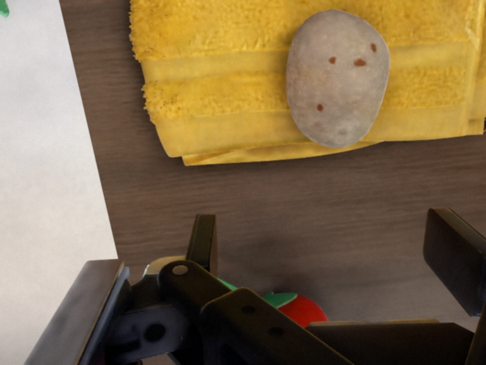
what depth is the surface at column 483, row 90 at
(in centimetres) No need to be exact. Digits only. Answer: 21
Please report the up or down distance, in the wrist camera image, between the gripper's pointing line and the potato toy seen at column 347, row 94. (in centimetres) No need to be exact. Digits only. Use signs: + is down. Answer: -5
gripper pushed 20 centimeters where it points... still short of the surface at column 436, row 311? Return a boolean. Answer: False
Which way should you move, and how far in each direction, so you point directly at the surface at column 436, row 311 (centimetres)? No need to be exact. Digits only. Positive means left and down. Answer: [-10, 10]
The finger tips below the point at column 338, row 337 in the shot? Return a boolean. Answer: False
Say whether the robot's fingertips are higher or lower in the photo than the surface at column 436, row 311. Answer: Higher
